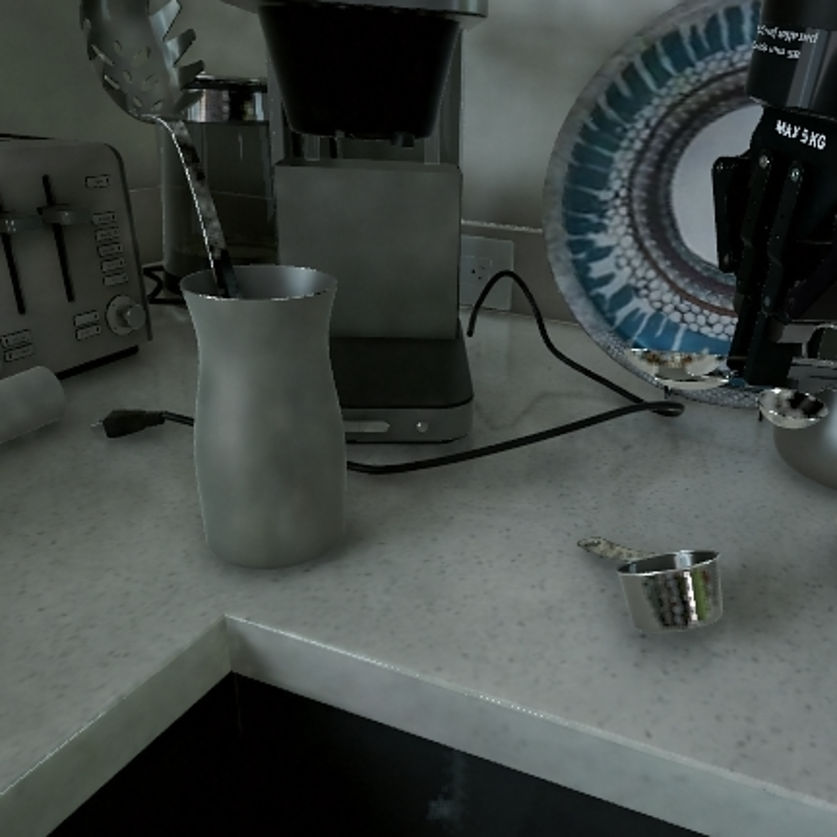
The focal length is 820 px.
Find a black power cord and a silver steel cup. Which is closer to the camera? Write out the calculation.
Black power cord: at (564, 431), depth ≈ 59.2 cm
Silver steel cup: at (272, 372), depth ≈ 43.2 cm
Comparison: 43.2 < 59.2
Closer: silver steel cup
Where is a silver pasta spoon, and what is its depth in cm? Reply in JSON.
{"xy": [136, 28], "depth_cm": 48.2}
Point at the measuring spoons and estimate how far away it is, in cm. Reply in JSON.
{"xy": [785, 402], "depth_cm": 37.8}
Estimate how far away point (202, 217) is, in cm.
45.9
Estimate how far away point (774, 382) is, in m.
0.402
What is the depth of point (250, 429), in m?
0.437
